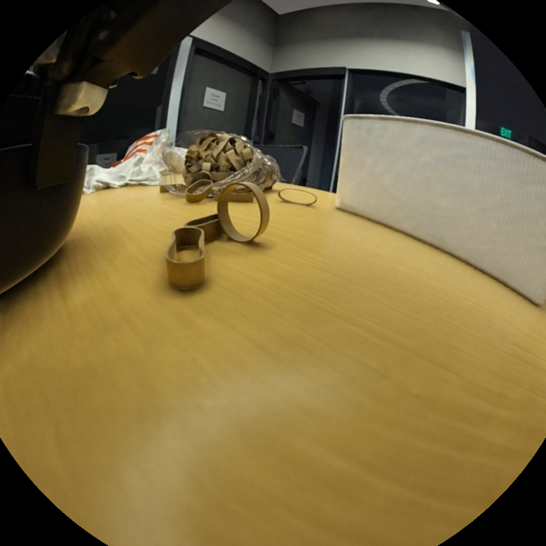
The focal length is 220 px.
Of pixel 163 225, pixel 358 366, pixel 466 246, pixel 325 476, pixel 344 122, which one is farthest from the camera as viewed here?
pixel 344 122

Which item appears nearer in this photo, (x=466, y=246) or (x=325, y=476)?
(x=325, y=476)

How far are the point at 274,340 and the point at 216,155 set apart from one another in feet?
1.075

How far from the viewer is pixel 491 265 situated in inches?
6.40

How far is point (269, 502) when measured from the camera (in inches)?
1.01

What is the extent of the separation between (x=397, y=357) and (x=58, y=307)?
0.135 meters

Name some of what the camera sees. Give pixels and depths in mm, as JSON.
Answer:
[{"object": "white bin", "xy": [414, 195], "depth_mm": 230}, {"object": "brown band", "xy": [194, 275], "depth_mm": 87}]

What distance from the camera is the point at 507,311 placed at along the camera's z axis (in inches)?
3.92

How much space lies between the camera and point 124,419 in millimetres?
35

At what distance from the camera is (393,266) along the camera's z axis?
0.470ft

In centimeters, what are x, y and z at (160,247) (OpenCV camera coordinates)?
(-7.0, -1.6, 12.4)

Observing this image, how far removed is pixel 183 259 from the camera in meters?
0.113

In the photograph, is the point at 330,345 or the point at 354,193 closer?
the point at 330,345

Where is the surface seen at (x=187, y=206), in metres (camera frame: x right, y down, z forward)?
(-0.102, -0.080, 0.240)

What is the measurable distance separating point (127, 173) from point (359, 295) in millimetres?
607

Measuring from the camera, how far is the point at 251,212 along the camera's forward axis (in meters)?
0.234

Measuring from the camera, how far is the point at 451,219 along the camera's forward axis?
19.7cm

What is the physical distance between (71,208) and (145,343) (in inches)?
3.86
